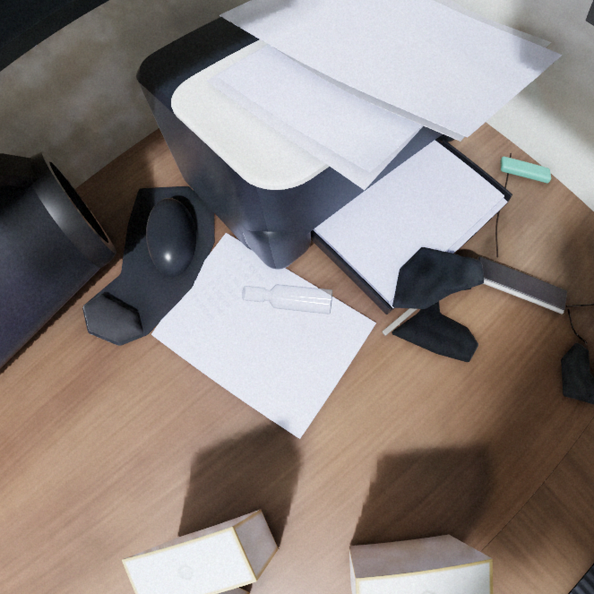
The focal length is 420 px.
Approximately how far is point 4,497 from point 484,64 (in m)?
0.69

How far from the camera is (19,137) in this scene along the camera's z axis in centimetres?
43.2

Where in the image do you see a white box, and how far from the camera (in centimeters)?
(241,561), 25.4 centimeters

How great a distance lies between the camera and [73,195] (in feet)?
1.59

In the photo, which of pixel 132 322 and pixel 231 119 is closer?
pixel 231 119

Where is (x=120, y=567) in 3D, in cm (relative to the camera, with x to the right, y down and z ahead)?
(-18.9, 28.9, 35.9)

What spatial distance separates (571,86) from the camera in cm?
38.5

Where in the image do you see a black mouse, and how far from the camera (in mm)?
(174, 253), 463 mm

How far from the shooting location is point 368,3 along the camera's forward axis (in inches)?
14.24

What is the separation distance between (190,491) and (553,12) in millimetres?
653

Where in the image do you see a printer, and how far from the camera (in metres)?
(307,142), 0.295 metres

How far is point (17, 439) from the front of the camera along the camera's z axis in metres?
0.42

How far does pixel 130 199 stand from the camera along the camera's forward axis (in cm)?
53.9

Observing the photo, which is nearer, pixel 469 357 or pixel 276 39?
pixel 276 39

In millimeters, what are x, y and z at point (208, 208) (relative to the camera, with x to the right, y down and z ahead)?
(-112, -112, 516)

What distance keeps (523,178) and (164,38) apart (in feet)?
1.72

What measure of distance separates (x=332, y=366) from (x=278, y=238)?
14.1 centimetres

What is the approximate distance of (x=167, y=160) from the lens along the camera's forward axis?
0.56 m

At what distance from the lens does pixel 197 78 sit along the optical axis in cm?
34.9

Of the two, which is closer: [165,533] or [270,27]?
[270,27]
